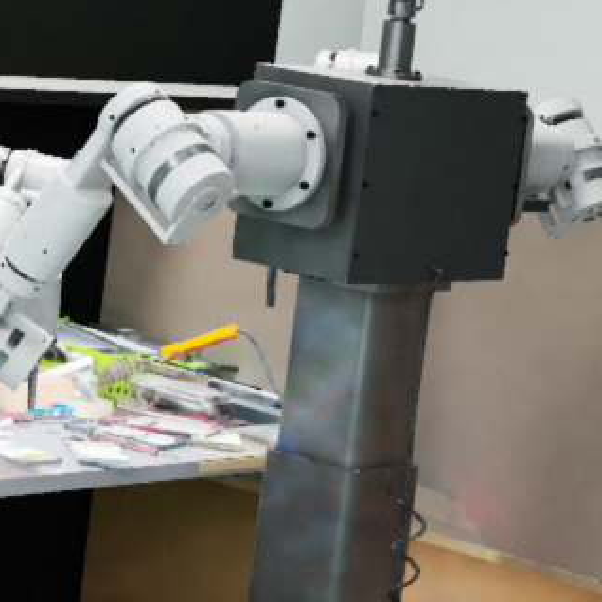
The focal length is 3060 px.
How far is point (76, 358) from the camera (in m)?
4.286
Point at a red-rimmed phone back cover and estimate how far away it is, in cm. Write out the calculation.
Position in the image: (184, 430)
Endpoints: (102, 416), (219, 434)
Apparent size = √((219 - 102)² + (434 - 416)²) = 118 px
Real size ≈ 16.8 cm
Depth = focal length · real size / apparent size = 3060 · 16.8 / 118 = 435.7 cm
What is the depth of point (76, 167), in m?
3.382
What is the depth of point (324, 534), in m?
3.607
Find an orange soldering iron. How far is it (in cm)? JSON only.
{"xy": [209, 339], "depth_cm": 421.8}
